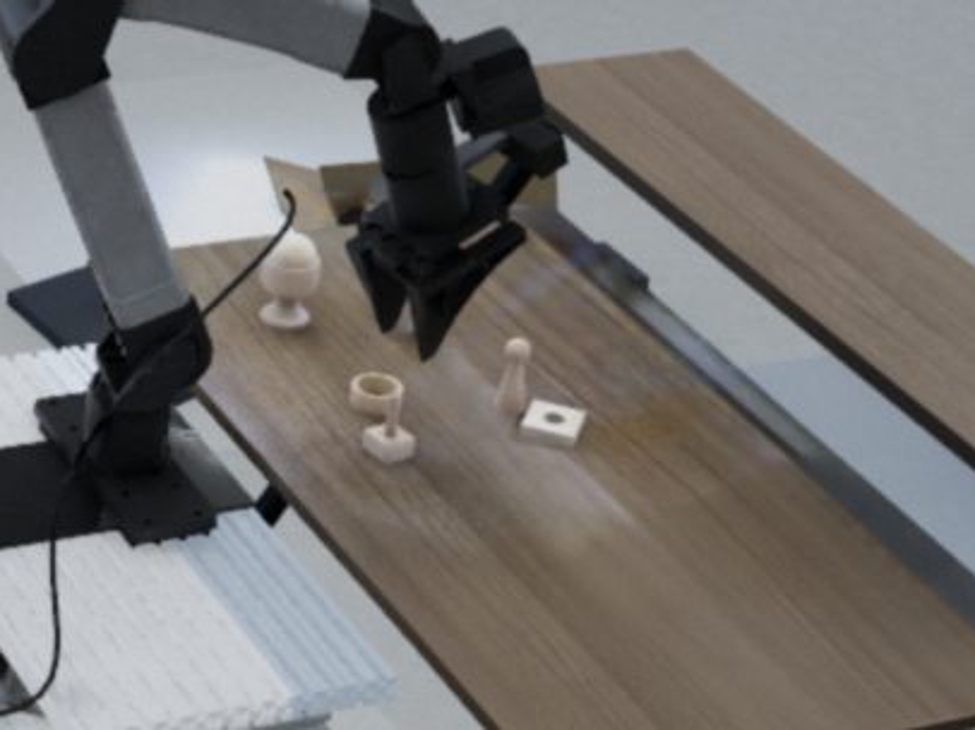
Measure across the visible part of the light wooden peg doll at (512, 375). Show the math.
True span ≈ 6.1 cm
Opposite edges: (509, 412), (516, 338)
Span in pixels = √((516 − 509)² + (412 − 338)²) = 74 px
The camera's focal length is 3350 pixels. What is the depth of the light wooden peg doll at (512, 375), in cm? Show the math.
Depth = focal length × true span ÷ span in pixels = 3350 × 6.1 ÷ 74 = 276.1 cm
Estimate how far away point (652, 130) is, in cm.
281.0
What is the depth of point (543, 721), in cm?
228.2
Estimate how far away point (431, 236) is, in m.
2.456
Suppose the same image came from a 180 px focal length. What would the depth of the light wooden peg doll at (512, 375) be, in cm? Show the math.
Depth = focal length × true span ÷ span in pixels = 180 × 6.1 ÷ 74 = 14.8 cm
